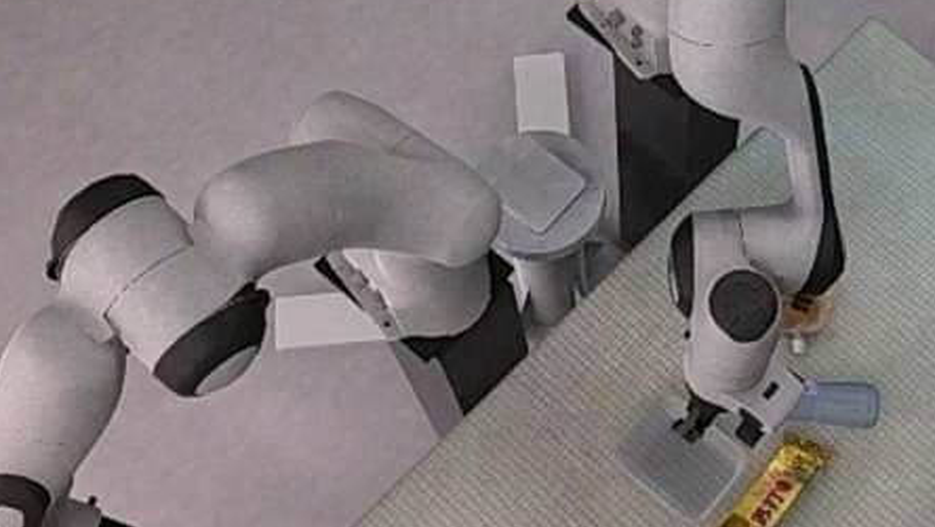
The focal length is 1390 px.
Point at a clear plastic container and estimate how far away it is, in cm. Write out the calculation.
Location: (695, 490)
Endpoints: (634, 421), (728, 496)
Span in the image = √((728 − 634)² + (496 − 421)²) = 120 px
True span ≈ 14.5 cm
Depth = focal length × true span ÷ span in the image = 1390 × 14.5 ÷ 120 = 168.0 cm
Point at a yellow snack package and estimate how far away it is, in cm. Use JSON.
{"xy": [763, 496], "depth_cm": 166.2}
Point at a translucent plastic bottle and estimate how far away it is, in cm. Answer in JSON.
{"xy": [826, 410], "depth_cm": 169.3}
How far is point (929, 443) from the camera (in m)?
1.72
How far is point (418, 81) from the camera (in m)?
2.76
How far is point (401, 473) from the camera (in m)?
2.46
